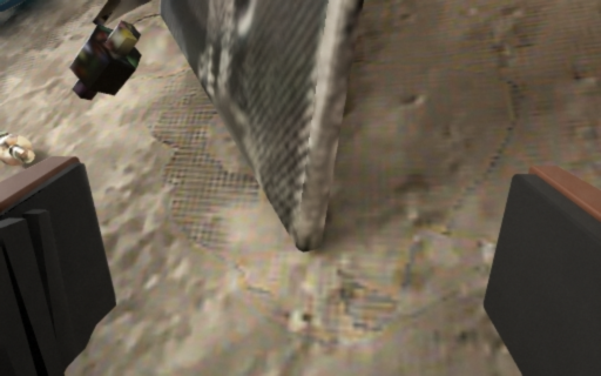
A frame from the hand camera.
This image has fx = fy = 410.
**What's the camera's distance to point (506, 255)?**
The depth is 64 mm.

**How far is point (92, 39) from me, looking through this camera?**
Around 127 mm.

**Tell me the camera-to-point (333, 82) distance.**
Looks like 105 mm.

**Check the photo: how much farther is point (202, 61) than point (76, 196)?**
117 mm farther.

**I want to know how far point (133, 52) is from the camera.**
138 mm or so.

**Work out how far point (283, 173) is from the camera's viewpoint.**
Maybe 132 mm.

